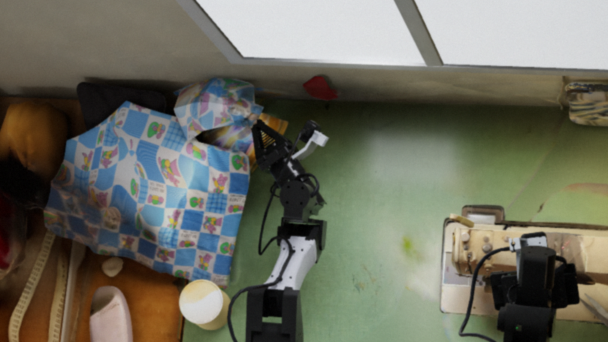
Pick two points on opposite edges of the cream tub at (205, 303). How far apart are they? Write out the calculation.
True size ≈ 8.3 cm
Edges: (194, 323), (216, 285)
Apparent size = √((216 - 194)² + (323 - 285)²) = 44 px
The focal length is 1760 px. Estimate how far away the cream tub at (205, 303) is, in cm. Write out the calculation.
Distance = focal length × true size / apparent size = 1760 × 8.3 / 44 = 332.0 cm
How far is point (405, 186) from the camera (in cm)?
340.0
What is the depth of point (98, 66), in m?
3.369
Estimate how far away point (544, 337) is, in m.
2.738
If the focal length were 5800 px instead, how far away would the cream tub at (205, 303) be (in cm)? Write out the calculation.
Distance = focal length × true size / apparent size = 5800 × 8.3 / 44 = 1094.1 cm
